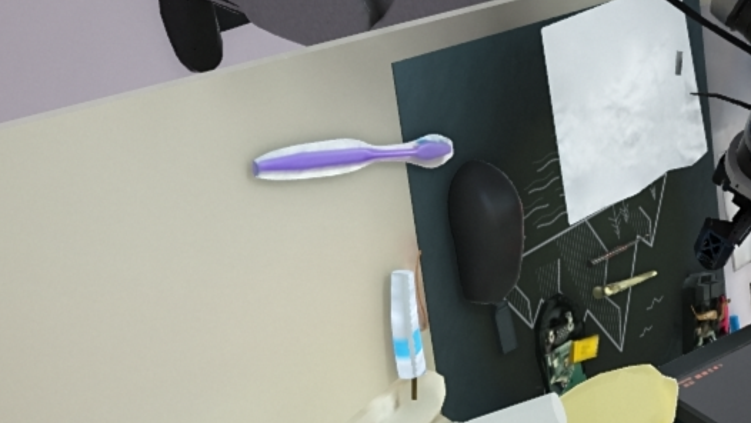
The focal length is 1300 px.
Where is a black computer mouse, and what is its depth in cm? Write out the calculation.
Location: (487, 277)
Opposite edges: (486, 163), (486, 304)
Apparent size = 304 − 163 = 141 px
Physical size ≈ 11.9 cm
Depth = focal length × physical size ÷ apparent size = 1300 × 11.9 ÷ 141 = 109.7 cm
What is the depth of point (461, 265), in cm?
108.5
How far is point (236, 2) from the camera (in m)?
1.623
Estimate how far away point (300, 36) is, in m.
1.556
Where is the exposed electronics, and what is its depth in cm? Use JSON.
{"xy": [558, 333], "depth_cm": 117.8}
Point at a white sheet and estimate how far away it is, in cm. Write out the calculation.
Location: (600, 152)
Opposite edges: (607, 2), (639, 191)
Apparent size = √((639 − 607)² + (191 − 2)²) = 192 px
Physical size ≈ 18.5 cm
Depth = focal length × physical size ÷ apparent size = 1300 × 18.5 ÷ 192 = 125.3 cm
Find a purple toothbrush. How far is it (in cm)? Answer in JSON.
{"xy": [303, 157], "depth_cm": 95.9}
